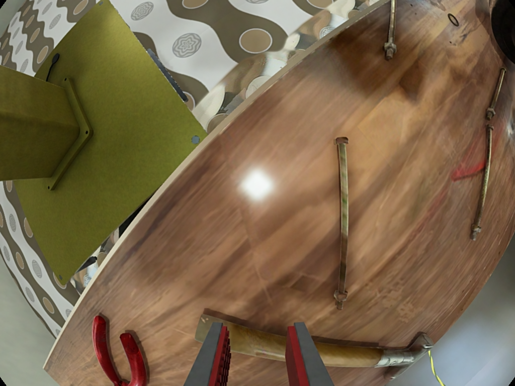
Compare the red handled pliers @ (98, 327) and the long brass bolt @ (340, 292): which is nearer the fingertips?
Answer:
The long brass bolt.
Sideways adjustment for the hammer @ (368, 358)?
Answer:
94mm right.
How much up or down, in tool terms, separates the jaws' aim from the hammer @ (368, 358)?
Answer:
72mm down.
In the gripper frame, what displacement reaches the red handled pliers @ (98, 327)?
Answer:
149mm left, 58mm down, 50mm forward.
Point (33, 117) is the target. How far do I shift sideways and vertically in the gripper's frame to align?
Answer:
325mm left, 174mm up.
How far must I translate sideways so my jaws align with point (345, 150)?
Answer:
55mm right.
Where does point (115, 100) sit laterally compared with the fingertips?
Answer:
246mm left.
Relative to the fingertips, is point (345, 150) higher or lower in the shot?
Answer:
Higher.
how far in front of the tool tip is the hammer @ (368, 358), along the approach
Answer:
42mm.
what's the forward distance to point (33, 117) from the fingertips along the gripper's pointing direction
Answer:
110mm.
